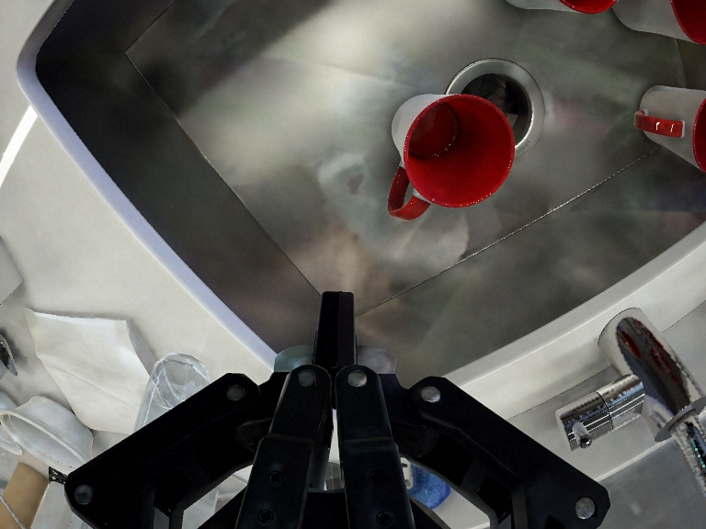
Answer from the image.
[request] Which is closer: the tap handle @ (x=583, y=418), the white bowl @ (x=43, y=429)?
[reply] The tap handle
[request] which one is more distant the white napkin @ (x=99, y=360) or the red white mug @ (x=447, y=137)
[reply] The red white mug
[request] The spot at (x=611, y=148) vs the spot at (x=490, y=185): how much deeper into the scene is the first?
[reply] 0.07 m
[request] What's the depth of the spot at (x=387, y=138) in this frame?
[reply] 0.35 m
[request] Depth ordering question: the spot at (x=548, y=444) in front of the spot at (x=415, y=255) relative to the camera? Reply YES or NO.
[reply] YES
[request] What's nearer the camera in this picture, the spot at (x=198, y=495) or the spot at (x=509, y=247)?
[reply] The spot at (x=198, y=495)
